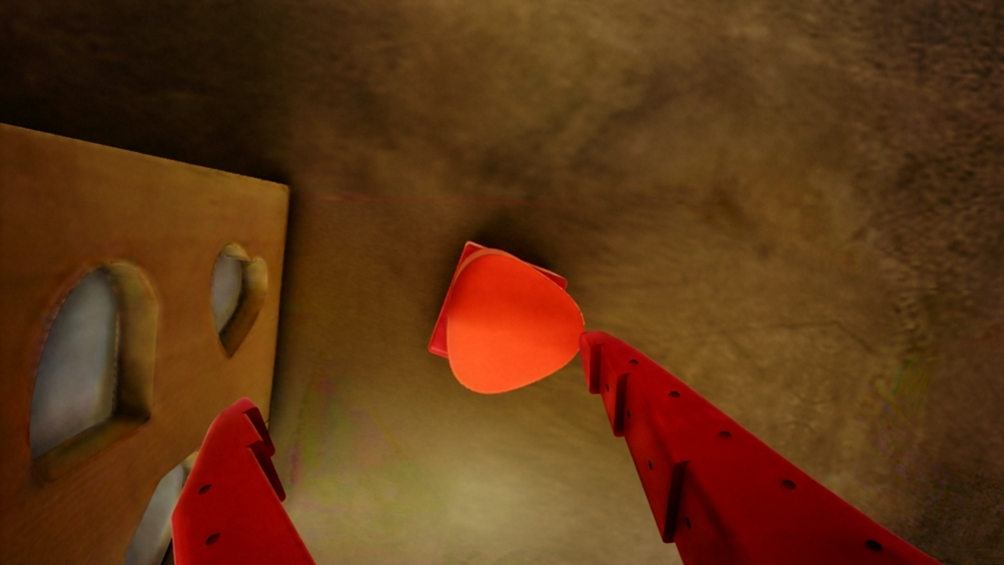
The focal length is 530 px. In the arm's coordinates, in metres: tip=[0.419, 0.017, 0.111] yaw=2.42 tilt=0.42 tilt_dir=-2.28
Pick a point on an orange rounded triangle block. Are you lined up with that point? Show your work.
Orange rounded triangle block: at (485, 337)
Going straight down, the gripper lands at: (489, 320)
Gap right in the image ~ -0.002 m
Gap up in the image ~ -0.004 m
Image right, in the arm's axes = (cos(yaw), sin(yaw)) = (cos(2.42), sin(2.42)) = (-0.751, 0.661)
Image up, in the arm's axes = (-sin(yaw), cos(yaw)) = (-0.661, -0.751)
Move = gap right * image right + gap up * image up = -0.002 * (-0.751, 0.661) + (-0.004) * (-0.661, -0.751) = (0.004, 0.002) m
Goal = tip + move = (0.419, 0.017) + (0.004, 0.002) = (0.423, 0.019) m
Distance to move = sqrt(0.004**2 + 0.002**2) = 0.004 m
Lined up (within 0.02 m)? 0.004 < 0.02, so yes
